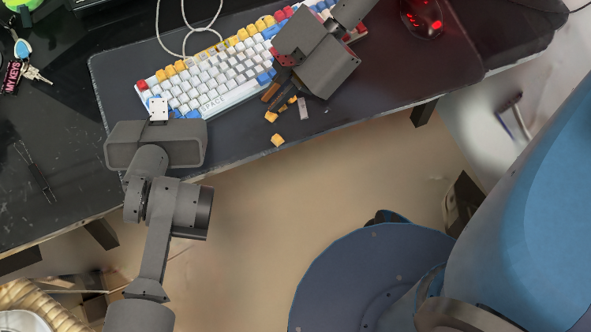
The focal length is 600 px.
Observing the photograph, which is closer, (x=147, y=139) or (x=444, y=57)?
(x=147, y=139)

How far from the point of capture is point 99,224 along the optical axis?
148.1cm

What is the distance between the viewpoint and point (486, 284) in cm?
47.3

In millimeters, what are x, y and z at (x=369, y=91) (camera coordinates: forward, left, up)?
(1063, -132, 133)

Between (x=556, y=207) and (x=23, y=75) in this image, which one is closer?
(x=556, y=207)

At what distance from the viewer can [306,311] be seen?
4.328 feet

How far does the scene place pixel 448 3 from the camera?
3.769 ft

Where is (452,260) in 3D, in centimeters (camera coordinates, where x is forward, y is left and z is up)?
(61.3, -16.1, -9.7)

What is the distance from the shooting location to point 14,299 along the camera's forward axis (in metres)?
1.176

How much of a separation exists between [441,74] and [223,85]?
1.288 feet

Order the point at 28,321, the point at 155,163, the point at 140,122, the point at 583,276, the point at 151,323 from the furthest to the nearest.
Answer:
the point at 28,321 → the point at 140,122 → the point at 155,163 → the point at 151,323 → the point at 583,276

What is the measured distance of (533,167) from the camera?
45.7 centimetres

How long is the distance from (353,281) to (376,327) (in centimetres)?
11.6

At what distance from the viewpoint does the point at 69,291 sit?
1344 millimetres

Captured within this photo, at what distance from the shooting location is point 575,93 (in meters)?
0.493

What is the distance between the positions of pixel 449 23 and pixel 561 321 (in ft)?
2.676

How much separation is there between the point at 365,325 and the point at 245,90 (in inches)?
23.90
